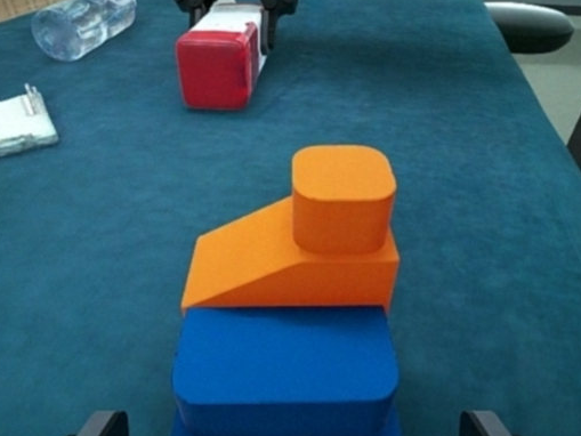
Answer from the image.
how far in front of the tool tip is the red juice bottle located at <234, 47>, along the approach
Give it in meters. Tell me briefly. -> 0.245 m or so.
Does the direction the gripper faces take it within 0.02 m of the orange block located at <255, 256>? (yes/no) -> no
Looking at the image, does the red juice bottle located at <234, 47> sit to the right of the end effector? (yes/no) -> no
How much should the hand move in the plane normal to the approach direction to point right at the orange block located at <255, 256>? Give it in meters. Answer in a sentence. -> You'd move 0.012 m to the left and 0.042 m up.
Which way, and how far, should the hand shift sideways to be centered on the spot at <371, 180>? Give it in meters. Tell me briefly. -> Should be 0.021 m to the right.
